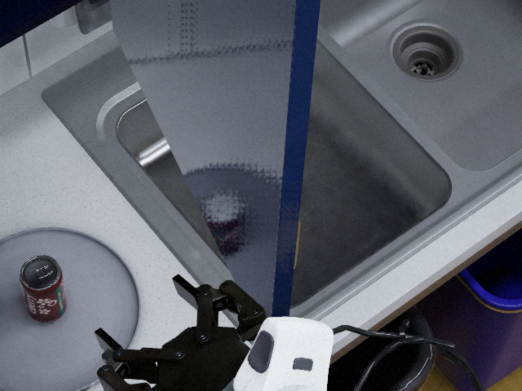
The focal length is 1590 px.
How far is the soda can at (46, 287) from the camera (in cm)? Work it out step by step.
Physical size ~ 5.7 cm
Edges: (23, 293), (64, 284)
Size in the image = sqrt((64 - 23)**2 + (293 - 284)**2) = 42 px
Distance = focal length * physical size / size in the image = 1590 * 5.7 / 42 = 215.8 cm
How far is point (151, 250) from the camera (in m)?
2.286
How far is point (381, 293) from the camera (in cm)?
226.1
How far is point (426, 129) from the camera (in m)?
2.558
